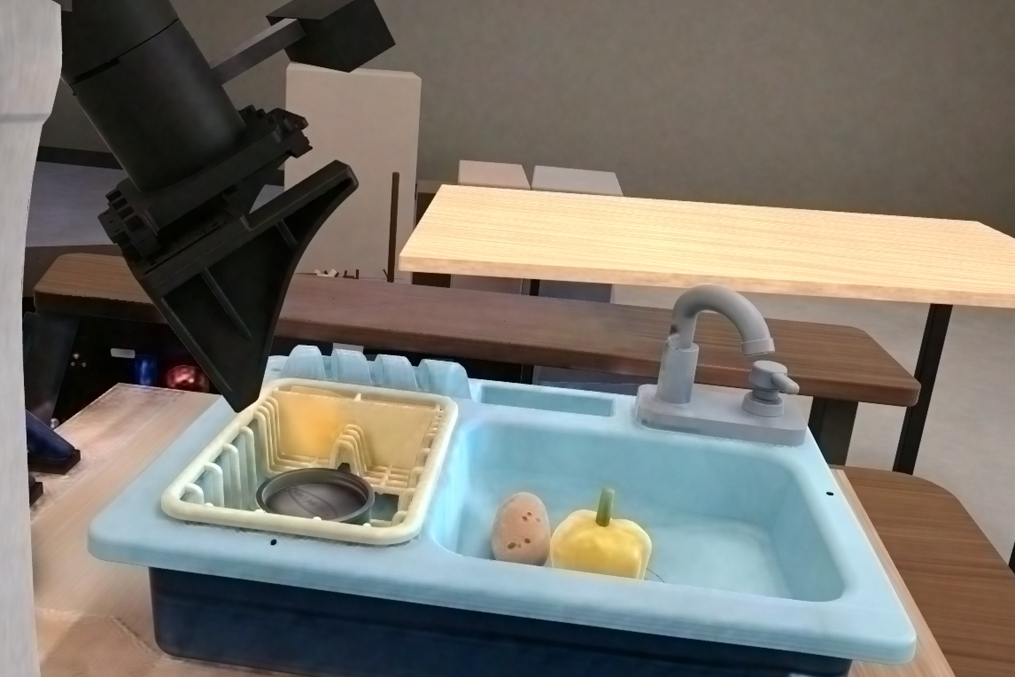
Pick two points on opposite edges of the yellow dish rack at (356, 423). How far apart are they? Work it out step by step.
Physical span ~ 13.2 cm
Edge pixels: (208, 444), (439, 473)
Apparent span = sqrt((439 - 208)**2 + (473 - 444)**2) = 233 px
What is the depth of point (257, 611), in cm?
47.6
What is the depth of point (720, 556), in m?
0.583
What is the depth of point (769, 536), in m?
0.601
